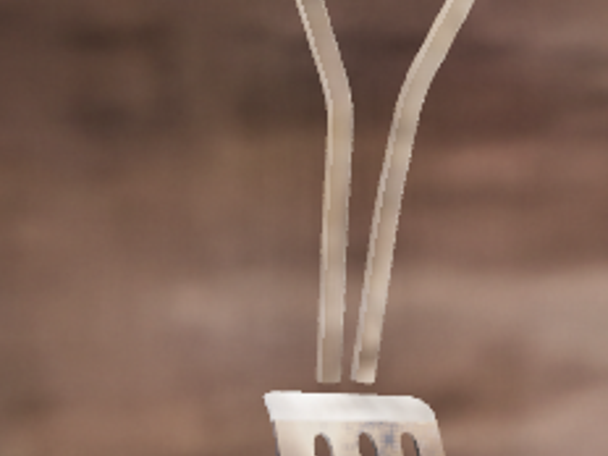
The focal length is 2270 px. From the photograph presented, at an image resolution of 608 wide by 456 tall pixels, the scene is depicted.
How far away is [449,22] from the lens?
0.24 metres

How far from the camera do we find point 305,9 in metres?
0.24

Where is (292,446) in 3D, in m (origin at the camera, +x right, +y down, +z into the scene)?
(-0.001, 0.023, 0.236)

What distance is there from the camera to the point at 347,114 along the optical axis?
0.793 ft

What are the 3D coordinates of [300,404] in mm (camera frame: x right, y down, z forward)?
(0, 19, 240)

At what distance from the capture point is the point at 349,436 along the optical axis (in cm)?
24.4

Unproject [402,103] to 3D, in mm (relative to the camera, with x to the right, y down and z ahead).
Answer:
(11, -13, 244)

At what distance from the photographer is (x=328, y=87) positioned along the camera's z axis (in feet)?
0.79

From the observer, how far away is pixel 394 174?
24.5cm

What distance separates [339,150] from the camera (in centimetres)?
24.2

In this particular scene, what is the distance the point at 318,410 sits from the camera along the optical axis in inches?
9.51

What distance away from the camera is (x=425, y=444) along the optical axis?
253 millimetres
